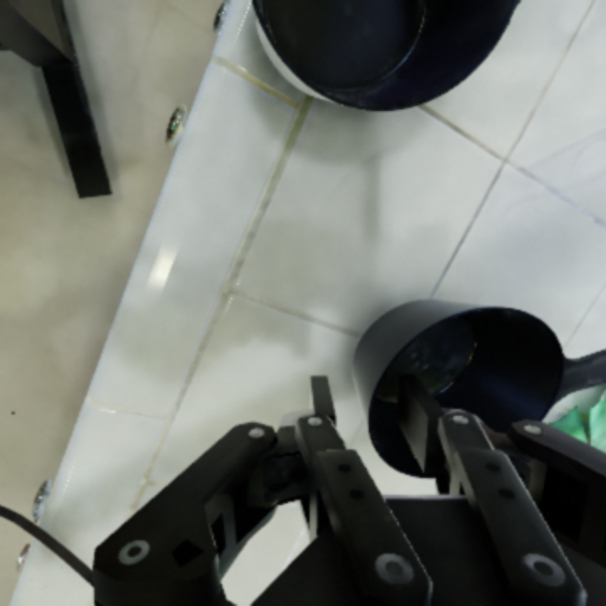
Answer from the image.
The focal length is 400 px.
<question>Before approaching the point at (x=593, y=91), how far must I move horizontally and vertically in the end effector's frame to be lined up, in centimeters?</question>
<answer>Move 12.0 centimeters right and 13.5 centimeters up.</answer>
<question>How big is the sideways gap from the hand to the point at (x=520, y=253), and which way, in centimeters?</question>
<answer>Roughly 9.7 centimeters right for the point at (x=520, y=253).</answer>
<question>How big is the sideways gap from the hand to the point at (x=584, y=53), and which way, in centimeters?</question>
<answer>Roughly 11.0 centimeters right for the point at (x=584, y=53).</answer>
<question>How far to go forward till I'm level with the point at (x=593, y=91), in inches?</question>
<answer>2.4 inches forward.</answer>
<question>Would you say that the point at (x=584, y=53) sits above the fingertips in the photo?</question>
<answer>Yes.</answer>
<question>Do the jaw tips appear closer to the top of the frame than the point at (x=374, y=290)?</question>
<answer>No.</answer>
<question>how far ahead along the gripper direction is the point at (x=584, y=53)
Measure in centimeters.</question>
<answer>I'd say 5.6 centimeters.</answer>
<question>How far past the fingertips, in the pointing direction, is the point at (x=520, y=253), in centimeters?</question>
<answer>Roughly 6.4 centimeters ahead of the tips.</answer>
